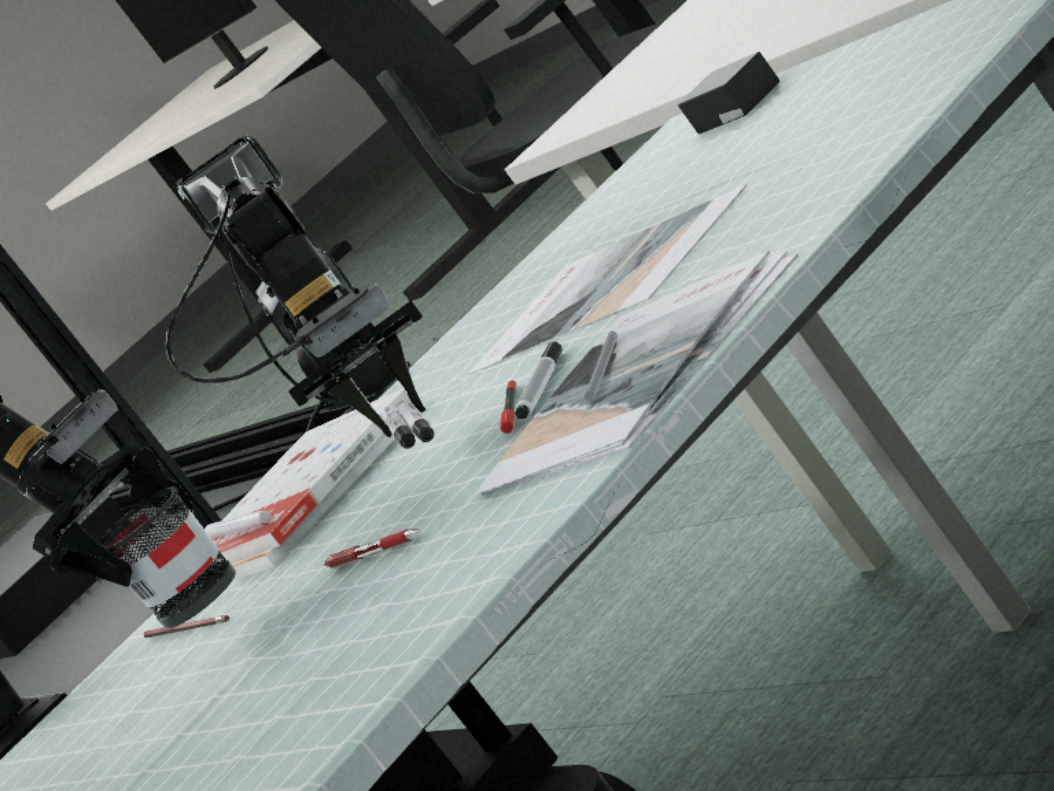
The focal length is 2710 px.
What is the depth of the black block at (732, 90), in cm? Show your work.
Physical span ≈ 11.2 cm
Edges: (689, 121), (769, 64)
Apparent span = √((769 - 689)² + (121 - 64)²) = 98 px
Distance from the camera = focal length × physical span / apparent span = 2710 × 11.2 / 98 = 309.7 cm
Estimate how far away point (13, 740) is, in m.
2.728
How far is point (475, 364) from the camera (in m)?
2.829
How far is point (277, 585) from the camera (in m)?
2.580
